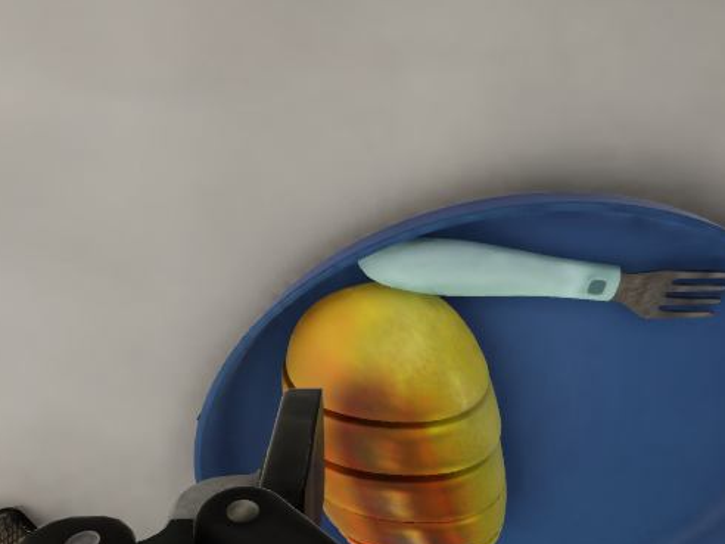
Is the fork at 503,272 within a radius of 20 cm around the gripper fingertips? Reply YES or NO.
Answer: YES
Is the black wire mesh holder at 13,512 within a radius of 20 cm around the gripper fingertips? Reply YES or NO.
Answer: NO
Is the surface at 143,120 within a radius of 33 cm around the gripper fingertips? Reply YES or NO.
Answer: YES
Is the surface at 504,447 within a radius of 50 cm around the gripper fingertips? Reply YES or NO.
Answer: YES
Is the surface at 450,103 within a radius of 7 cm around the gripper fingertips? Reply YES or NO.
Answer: NO
